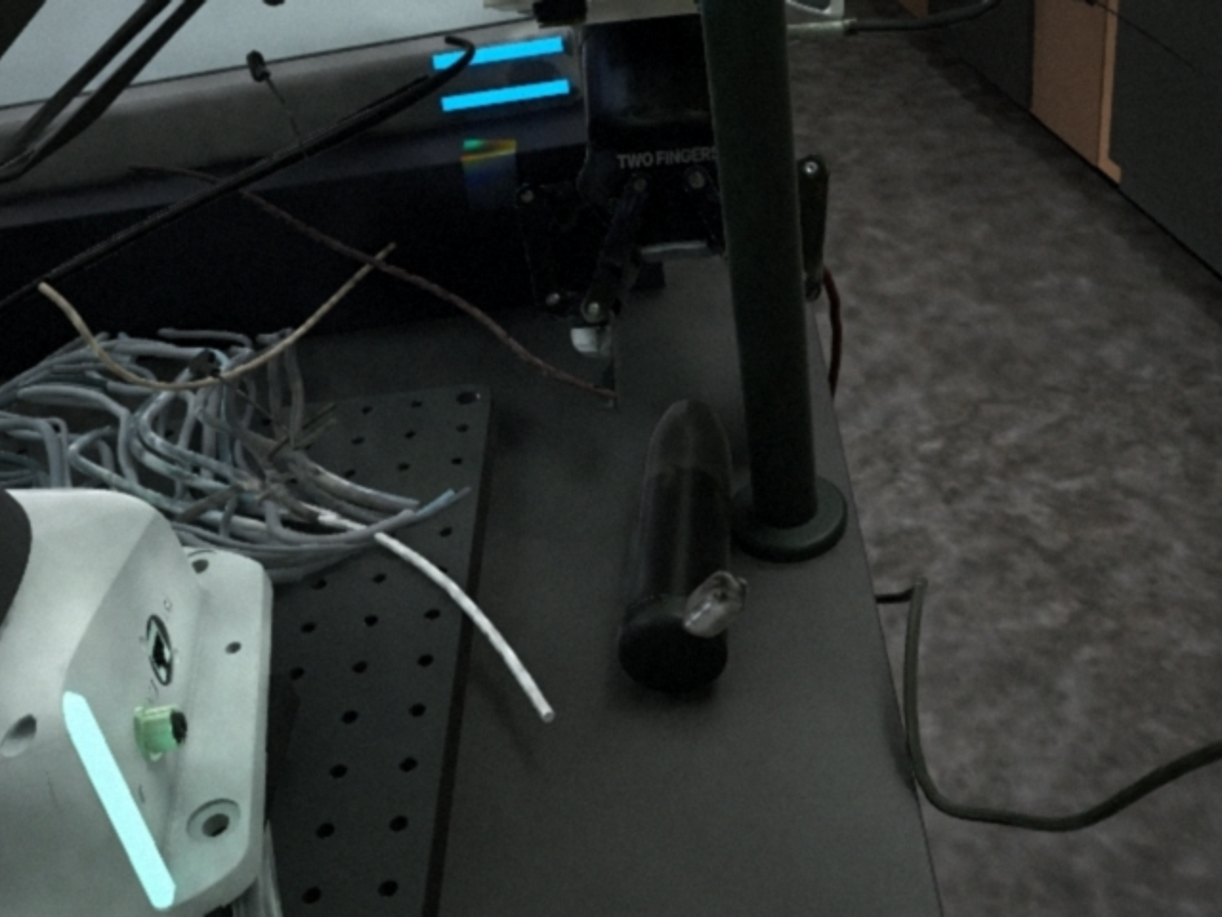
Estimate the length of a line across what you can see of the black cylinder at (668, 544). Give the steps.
Real size ≈ 3.8 cm
Opposite edges: (632, 539), (729, 553)
Size in the image = √((729 - 632)² + (553 - 539)²) = 98 px
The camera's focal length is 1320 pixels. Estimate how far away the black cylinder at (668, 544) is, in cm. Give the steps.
Depth = focal length · real size / size in the image = 1320 · 3.8 / 98 = 51.2 cm
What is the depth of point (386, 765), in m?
0.467
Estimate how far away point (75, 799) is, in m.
0.353
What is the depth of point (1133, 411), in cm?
216.5
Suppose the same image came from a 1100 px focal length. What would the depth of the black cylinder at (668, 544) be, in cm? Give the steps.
Depth = focal length · real size / size in the image = 1100 · 3.8 / 98 = 42.7 cm
